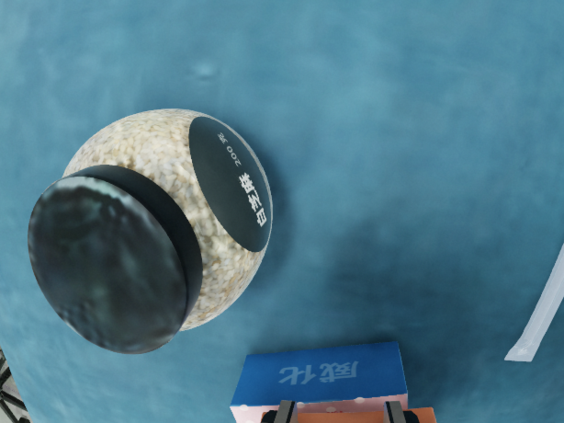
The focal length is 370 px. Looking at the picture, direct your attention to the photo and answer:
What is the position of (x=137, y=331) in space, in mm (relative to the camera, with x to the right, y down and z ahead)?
(-51, 40, 116)

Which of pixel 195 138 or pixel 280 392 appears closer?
pixel 195 138

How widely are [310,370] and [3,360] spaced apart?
1879 millimetres

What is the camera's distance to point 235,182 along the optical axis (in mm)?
132

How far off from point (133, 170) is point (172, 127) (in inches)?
0.97

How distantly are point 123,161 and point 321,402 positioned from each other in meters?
0.147

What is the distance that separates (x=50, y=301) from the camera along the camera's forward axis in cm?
11.9

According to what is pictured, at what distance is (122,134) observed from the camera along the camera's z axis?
0.402 ft

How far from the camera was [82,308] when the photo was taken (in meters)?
0.117

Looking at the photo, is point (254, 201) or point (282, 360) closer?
point (254, 201)

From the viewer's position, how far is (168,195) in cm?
11.3

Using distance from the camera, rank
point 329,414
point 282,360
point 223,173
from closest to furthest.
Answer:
point 223,173, point 329,414, point 282,360

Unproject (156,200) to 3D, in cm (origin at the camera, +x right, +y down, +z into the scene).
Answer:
(-3.7, -0.3, 10.6)

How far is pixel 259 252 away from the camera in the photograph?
0.149 m

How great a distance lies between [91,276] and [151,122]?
0.057 meters

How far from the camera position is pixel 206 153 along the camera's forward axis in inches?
5.00

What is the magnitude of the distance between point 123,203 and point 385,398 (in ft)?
0.501

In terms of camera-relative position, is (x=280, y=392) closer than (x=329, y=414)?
No

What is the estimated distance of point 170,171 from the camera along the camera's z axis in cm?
11.9

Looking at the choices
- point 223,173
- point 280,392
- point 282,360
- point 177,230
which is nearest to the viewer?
point 177,230

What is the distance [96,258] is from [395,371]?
0.158 metres

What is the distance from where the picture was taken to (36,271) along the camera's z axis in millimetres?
116

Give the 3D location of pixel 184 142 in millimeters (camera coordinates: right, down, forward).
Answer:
(-34, -24, 125)
